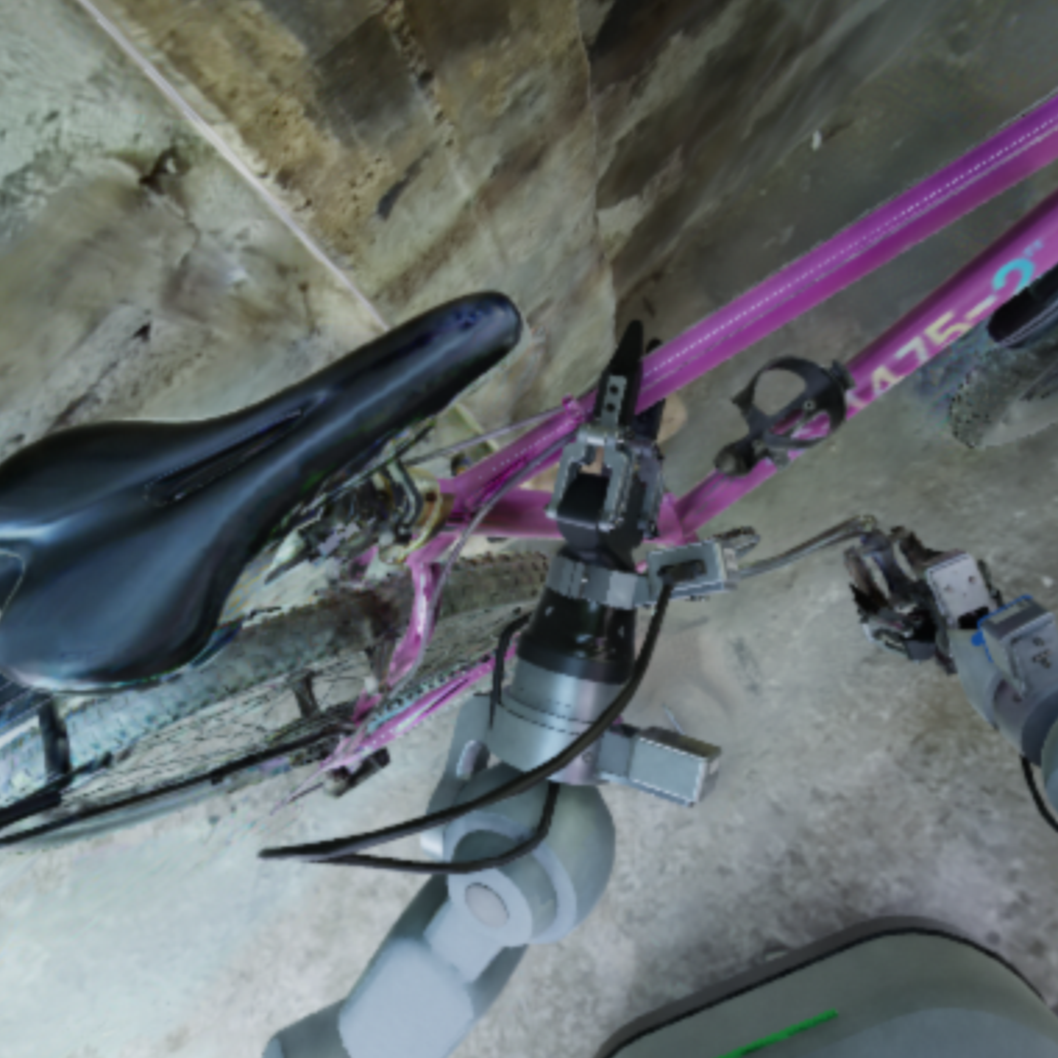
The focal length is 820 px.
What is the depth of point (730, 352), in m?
0.459
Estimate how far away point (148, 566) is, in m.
0.347
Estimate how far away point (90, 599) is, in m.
0.343
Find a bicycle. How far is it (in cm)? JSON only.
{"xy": [171, 616], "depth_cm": 35.0}
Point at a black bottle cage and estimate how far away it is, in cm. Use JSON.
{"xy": [739, 452], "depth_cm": 73.0}
